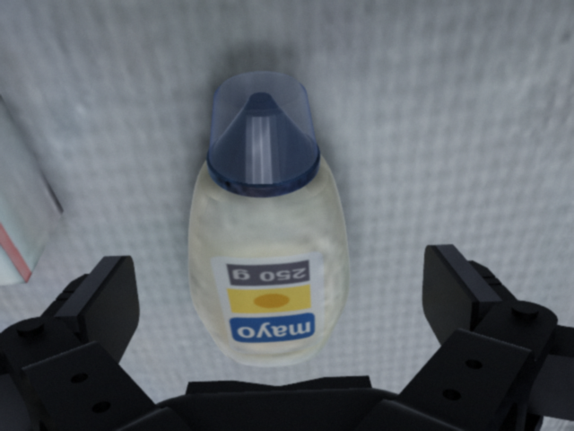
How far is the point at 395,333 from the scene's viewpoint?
1.058 feet

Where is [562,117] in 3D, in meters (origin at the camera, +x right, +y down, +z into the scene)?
(0.120, -0.043, 0.225)

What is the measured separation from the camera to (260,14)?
19.3cm

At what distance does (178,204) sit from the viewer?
0.817ft

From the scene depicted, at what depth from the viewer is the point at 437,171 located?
24.2 cm

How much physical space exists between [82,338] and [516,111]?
19.4 cm

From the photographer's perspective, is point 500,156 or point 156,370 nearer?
point 500,156

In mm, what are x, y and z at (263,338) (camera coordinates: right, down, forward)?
(-11, 59, 249)

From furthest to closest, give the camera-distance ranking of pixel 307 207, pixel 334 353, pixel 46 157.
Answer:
pixel 334 353
pixel 46 157
pixel 307 207

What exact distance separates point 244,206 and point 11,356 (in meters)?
0.111

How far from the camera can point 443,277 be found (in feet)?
0.428

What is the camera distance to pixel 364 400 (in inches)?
3.20

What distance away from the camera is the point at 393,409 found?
0.219 feet

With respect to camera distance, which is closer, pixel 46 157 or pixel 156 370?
pixel 46 157

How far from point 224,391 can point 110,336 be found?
0.169 feet

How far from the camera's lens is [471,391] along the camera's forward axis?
0.241ft

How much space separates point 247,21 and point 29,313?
0.695 ft
